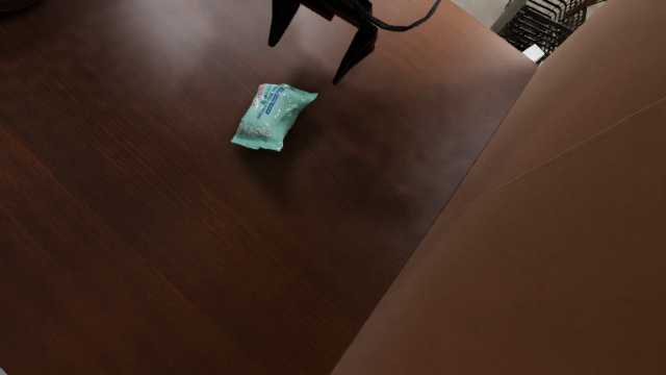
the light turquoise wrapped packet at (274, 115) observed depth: 37.0 centimeters
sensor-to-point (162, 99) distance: 39.7 centimeters
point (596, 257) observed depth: 11.5 centimeters
